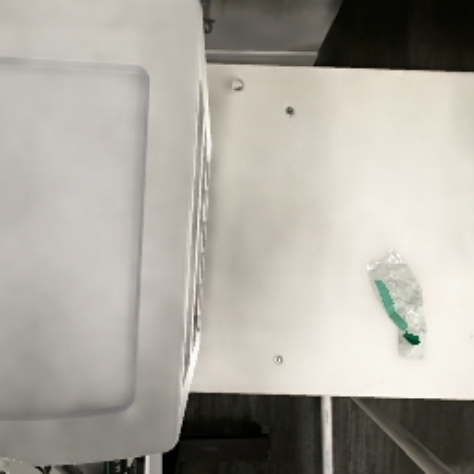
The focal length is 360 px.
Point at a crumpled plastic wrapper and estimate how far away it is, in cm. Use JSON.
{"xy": [393, 281], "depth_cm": 31.6}
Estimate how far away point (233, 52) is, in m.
1.033
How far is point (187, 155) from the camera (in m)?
0.148
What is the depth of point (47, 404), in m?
0.158
